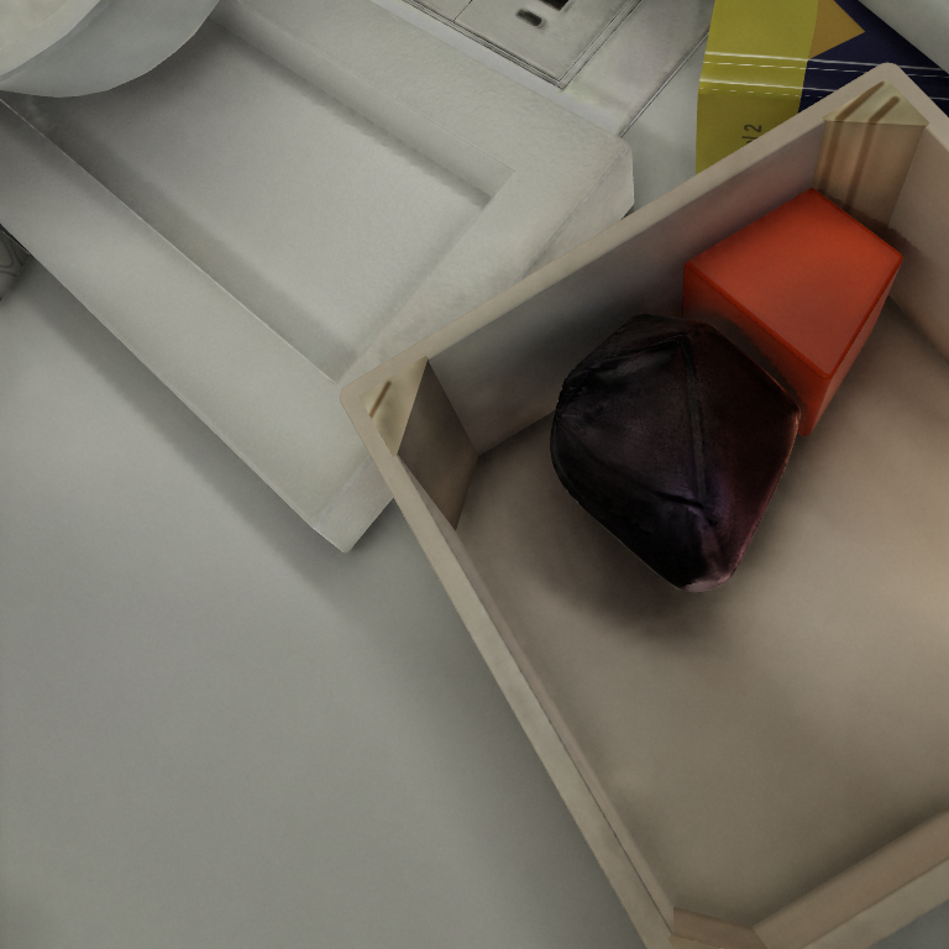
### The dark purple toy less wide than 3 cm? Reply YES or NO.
NO.

